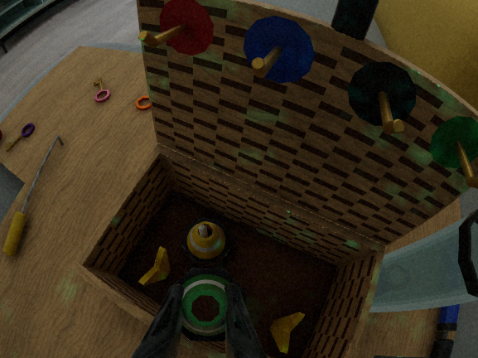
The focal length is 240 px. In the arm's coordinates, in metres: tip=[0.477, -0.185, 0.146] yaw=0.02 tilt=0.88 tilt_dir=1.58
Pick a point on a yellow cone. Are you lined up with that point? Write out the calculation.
Yellow cone: at (201, 251)
Going straight down, the gripper lands at: (209, 293)
Offset right in the picture ≈ -0.005 m
Offset up in the picture ≈ 0.027 m
Picture right, in the arm's axes = (cos(yaw), sin(yaw)) = (cos(0.02), sin(0.02)) = (1.000, 0.020)
Picture up, in the arm's axes = (-sin(yaw), cos(yaw)) = (-0.020, 1.000)
Move = offset right × picture right + offset up × picture up = -0.005 × (1.000, 0.020) + 0.027 × (-0.020, 1.000) = (-0.006, 0.027) m
Goal = tip + move = (0.477, -0.185) + (-0.006, 0.027) = (0.471, -0.158) m
Distance to move = √((-0.006)² + 0.027²) = 0.028 m
Lined up (within 0.02 m)? 0.028 ≥ 0.02, so no
